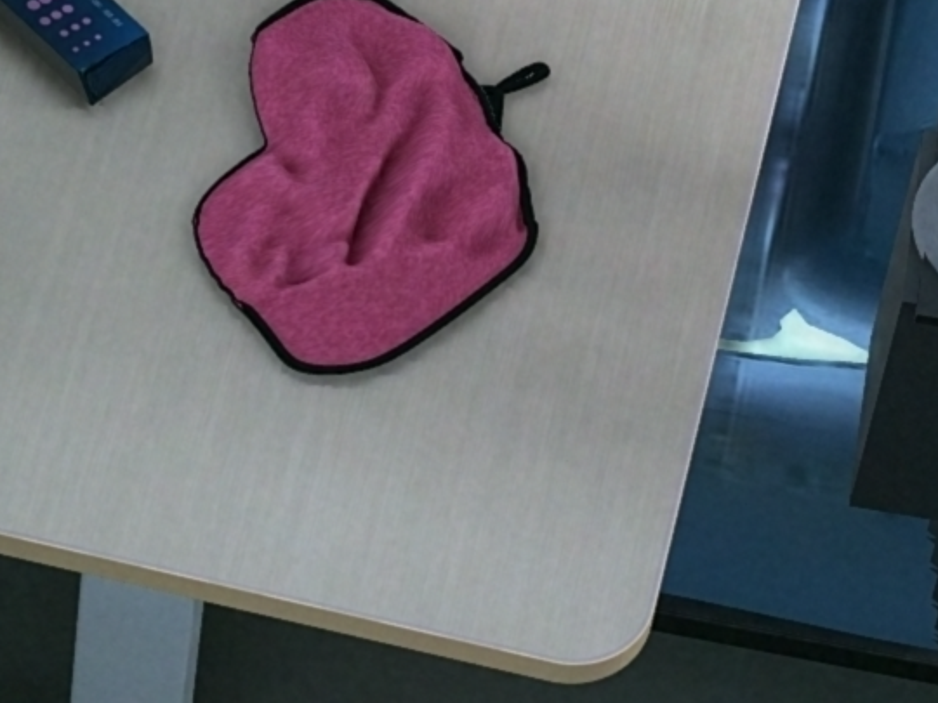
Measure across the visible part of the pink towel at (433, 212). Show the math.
True span ≈ 19.8 cm
Edge pixels: (250, 153), (534, 245)
Span in the image = sqrt((534 - 250)^2 + (245 - 153)^2) = 299 px
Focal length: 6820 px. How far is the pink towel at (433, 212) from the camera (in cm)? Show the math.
Depth = focal length * true span / span in the image = 6820 * 19.8 / 299 = 451.6 cm
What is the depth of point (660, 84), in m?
4.581
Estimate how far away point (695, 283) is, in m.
4.493
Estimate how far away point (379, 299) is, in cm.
444.4
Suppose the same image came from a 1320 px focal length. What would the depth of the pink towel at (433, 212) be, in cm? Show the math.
Depth = focal length * true span / span in the image = 1320 * 19.8 / 299 = 87.4 cm
